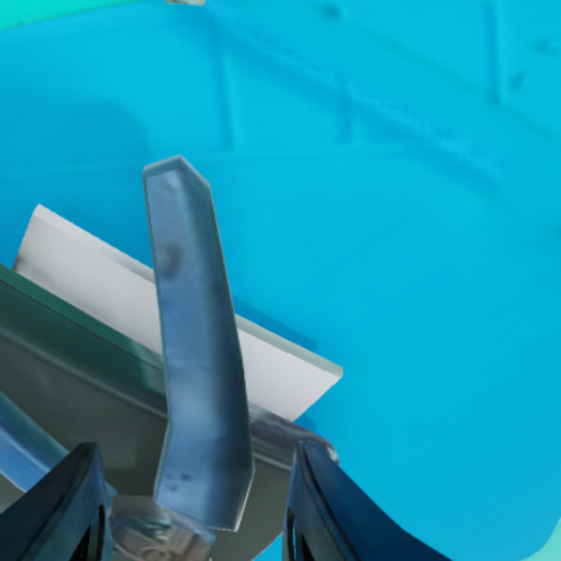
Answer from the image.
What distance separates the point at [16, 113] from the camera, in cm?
9.6
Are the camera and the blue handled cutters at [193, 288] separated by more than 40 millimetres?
Yes
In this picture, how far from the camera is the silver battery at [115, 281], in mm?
98
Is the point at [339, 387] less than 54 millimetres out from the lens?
No
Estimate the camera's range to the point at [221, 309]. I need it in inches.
3.4
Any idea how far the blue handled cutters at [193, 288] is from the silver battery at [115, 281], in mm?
22
